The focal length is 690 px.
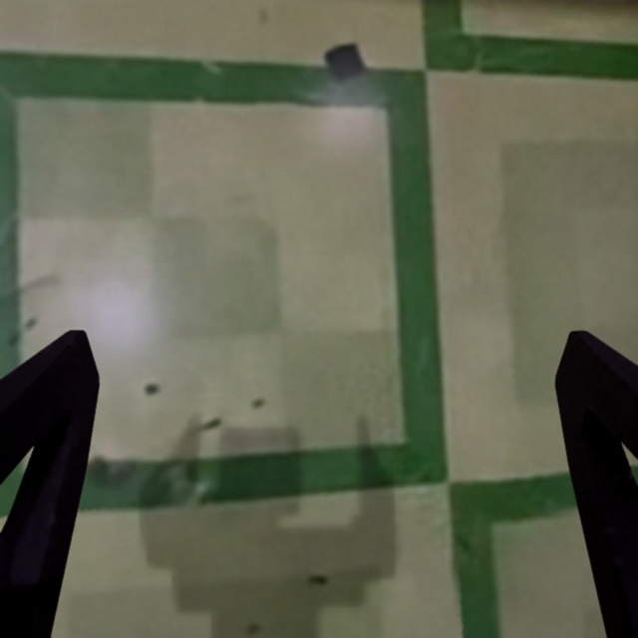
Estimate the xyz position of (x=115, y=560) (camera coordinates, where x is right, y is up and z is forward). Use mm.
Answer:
(-123, -146, 419)

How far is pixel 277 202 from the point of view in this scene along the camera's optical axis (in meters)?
0.456

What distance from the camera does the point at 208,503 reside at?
1.419 ft

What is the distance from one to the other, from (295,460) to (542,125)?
29.6 centimetres

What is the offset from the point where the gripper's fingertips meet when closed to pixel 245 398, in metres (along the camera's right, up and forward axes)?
(-0.048, -0.044, 0.310)

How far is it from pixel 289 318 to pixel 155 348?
8.8 centimetres

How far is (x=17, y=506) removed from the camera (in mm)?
115

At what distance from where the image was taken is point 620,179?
0.510m

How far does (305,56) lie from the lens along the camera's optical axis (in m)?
0.468

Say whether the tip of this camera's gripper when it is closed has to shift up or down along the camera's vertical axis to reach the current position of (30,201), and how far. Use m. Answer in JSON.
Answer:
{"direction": "up", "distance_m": 0.078}

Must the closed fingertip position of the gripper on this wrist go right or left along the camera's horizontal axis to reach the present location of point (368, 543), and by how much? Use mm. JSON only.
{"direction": "right", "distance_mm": 31}

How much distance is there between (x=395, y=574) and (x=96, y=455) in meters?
0.206

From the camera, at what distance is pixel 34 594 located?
109 mm

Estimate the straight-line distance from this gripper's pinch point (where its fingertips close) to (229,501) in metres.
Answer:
0.327

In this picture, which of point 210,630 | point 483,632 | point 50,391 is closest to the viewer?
point 50,391

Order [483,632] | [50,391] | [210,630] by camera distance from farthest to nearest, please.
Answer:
1. [483,632]
2. [210,630]
3. [50,391]

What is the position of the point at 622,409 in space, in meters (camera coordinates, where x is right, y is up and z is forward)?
(0.047, -0.014, 0.106)

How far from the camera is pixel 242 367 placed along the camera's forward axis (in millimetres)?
443

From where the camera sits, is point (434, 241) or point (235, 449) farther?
point (434, 241)

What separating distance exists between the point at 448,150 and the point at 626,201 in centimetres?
14.2

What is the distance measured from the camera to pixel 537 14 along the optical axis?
0.507 meters

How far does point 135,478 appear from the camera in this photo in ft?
1.393

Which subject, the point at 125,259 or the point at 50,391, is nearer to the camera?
the point at 50,391

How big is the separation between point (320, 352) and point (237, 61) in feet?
0.657

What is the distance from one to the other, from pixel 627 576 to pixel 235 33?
431 millimetres

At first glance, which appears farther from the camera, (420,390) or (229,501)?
(420,390)

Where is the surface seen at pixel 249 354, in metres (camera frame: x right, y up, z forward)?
(-0.045, -0.023, 0.445)
